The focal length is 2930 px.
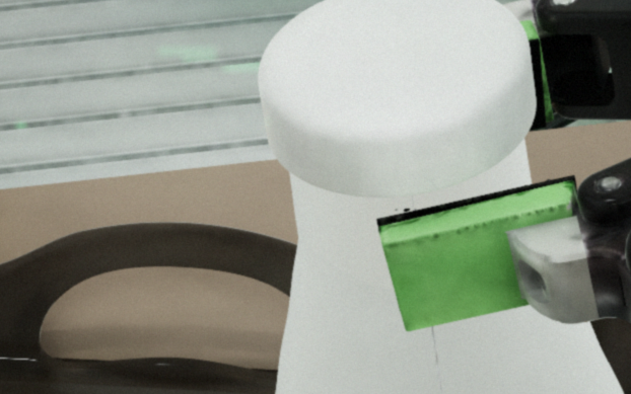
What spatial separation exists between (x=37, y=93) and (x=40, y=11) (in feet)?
0.213

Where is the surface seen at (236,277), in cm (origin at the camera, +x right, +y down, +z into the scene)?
(-2.4, 2.4, 88.1)

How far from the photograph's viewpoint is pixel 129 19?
128.4 centimetres

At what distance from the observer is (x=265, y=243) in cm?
83.4

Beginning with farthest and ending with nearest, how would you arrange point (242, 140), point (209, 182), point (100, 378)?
point (242, 140), point (209, 182), point (100, 378)

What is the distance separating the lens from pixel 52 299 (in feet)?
2.748

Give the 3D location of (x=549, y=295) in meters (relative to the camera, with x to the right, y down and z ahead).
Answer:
(0.044, 0.018, 0.547)

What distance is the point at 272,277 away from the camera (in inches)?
32.84

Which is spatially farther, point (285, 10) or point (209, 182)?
point (285, 10)

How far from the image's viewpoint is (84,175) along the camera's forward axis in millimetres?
1187

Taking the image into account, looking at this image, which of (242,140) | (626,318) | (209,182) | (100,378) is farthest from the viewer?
(242,140)

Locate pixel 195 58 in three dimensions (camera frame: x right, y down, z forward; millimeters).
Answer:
(-52, -60, 1260)

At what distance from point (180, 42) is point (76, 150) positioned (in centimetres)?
9.3

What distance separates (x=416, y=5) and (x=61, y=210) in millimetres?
351

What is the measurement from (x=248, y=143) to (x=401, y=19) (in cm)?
64.3

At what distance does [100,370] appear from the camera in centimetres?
83.7

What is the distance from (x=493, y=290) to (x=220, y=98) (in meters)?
0.684

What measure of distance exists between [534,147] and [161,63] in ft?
1.132

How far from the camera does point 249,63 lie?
4.126 feet

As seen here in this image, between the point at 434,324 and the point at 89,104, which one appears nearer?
the point at 434,324

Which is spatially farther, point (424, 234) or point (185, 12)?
point (185, 12)

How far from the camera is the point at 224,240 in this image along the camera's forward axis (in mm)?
834

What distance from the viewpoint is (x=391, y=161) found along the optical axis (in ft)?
1.789
